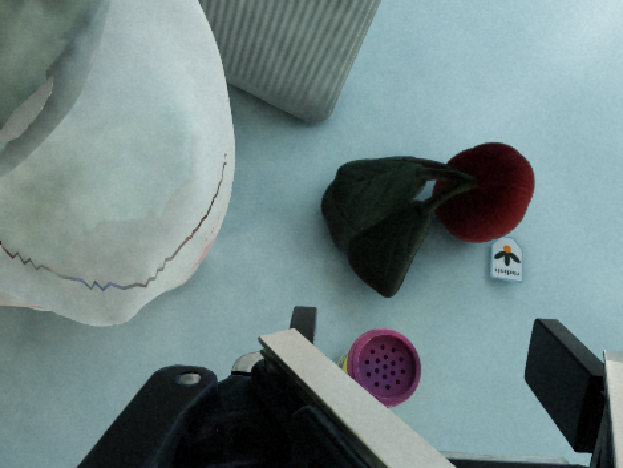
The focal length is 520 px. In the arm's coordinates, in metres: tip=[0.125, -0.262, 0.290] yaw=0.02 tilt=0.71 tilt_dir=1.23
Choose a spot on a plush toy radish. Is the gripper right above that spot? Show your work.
Plush toy radish: pixel (494, 186)
Going straight down, the gripper lands at: (269, 392)
Error right in the image ≈ 0.149 m
Error up in the image ≈ 0.163 m
Image right, in the arm's axes = (cos(yaw), sin(yaw)) = (cos(0.02), sin(0.02)) = (1.000, 0.020)
Image up, in the arm's axes = (-sin(yaw), cos(yaw)) = (-0.020, 1.000)
Move = error right × image right + error up × image up = 0.149 × (1.000, 0.020) + 0.163 × (-0.020, 1.000) = (0.146, 0.166) m
Goal = tip + move = (0.125, -0.262) + (0.146, 0.166) = (0.271, -0.096) m
Distance to move = √(0.146² + 0.166²) = 0.221 m
Lined up (within 0.02 m)? 0.221 ≥ 0.02, so no
